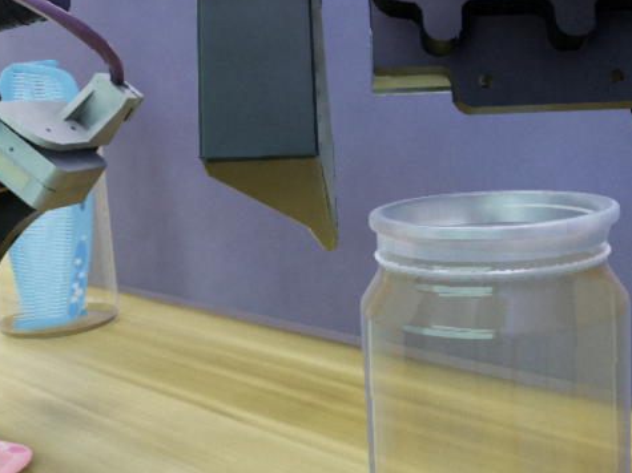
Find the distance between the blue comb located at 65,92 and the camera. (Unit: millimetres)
680

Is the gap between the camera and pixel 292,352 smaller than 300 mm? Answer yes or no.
no

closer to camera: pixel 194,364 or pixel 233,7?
pixel 233,7

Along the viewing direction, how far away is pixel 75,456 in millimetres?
435

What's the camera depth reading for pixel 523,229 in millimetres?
237

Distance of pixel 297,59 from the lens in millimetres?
157

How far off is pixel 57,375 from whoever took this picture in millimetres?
563

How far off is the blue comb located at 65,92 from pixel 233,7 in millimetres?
553

